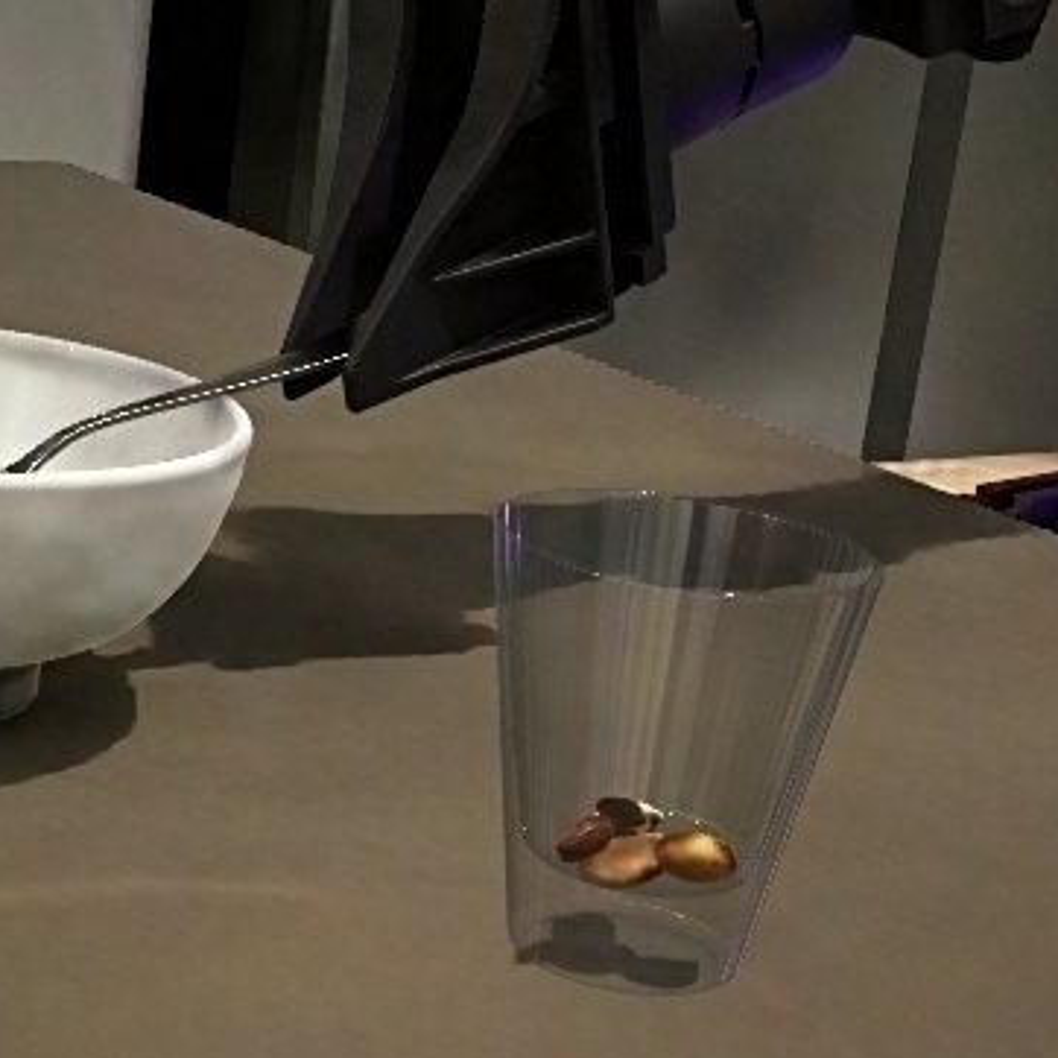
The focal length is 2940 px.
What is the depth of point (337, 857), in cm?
62.6
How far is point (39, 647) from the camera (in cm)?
64.8
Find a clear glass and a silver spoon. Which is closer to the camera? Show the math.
Clear glass: pixel (735, 670), depth ≈ 53.8 cm
Silver spoon: pixel (320, 352), depth ≈ 72.7 cm
Compare the depths: 53.8 < 72.7
Answer: clear glass
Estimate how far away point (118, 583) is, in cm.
64.3
